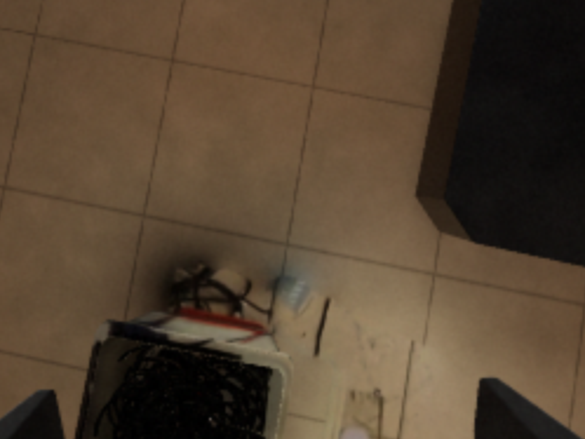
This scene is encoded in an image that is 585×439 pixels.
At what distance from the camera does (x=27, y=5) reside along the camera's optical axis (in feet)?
3.919

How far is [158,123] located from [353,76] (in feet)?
1.412

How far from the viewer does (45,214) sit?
4.043 ft

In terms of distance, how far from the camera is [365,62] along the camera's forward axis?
122.9cm

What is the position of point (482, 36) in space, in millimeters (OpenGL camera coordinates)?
(326, 323, -997)

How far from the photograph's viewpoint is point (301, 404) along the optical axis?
4.201 feet

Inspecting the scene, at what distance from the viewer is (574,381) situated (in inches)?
50.94

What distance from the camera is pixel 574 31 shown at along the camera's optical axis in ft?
3.287

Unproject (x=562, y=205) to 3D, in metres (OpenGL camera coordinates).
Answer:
(0.450, 0.034, -1.024)

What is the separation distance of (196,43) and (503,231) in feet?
2.341

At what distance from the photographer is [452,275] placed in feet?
4.166

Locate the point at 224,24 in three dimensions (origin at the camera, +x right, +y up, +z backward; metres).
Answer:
(-0.150, 0.429, -1.212)

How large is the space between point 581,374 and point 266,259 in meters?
0.678

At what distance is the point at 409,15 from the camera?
1224 mm

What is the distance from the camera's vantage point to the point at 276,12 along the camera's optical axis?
3.982ft
